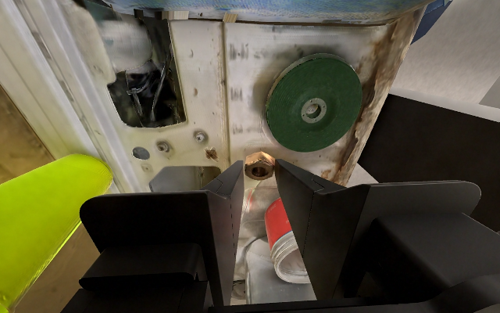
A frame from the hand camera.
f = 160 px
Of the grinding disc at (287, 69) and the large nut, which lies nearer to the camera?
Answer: the large nut
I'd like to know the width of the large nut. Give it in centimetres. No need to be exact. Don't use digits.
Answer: two centimetres
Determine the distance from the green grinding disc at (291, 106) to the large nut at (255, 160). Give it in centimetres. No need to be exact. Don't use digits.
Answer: nine centimetres
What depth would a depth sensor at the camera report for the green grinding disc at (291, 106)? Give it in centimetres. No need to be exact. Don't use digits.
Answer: seventeen centimetres
